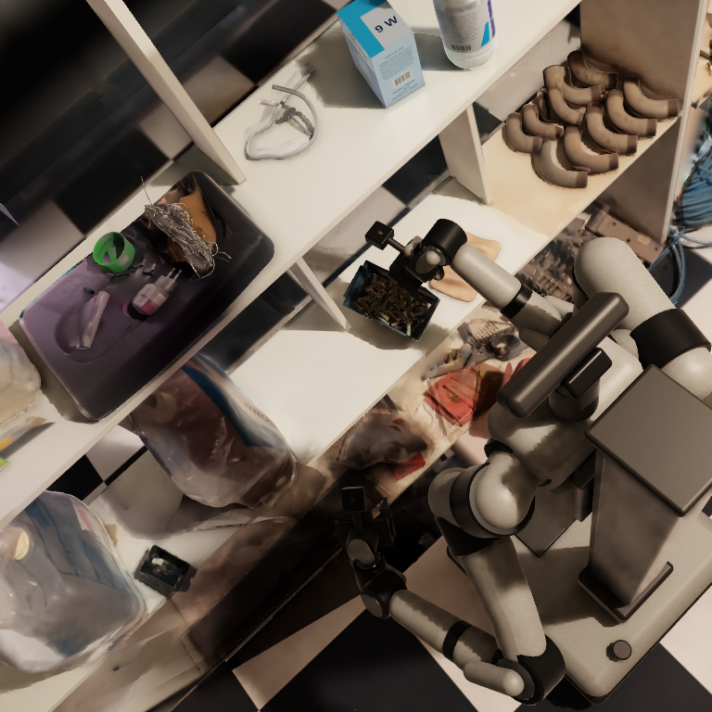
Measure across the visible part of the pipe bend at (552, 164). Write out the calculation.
Real size ~ 13.7 cm
Edges: (534, 148), (579, 188)
Size in pixels = sqrt((579 - 534)**2 + (188 - 148)**2) = 60 px
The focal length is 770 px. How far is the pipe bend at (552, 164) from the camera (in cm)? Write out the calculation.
Depth = focal length * real size / size in pixels = 770 * 13.7 / 60 = 175.8 cm
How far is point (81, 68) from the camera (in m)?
2.80
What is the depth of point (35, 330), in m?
1.08
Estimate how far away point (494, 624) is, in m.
1.08
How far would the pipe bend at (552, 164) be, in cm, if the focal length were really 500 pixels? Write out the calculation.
Depth = focal length * real size / size in pixels = 500 * 13.7 / 60 = 114.2 cm
